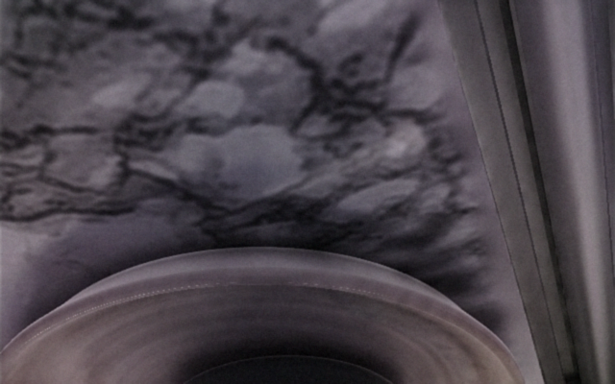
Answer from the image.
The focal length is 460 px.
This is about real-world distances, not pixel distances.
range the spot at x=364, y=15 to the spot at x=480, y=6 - 6.6 centimeters
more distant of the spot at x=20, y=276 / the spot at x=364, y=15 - the spot at x=20, y=276
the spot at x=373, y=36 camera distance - 9.2 centimeters
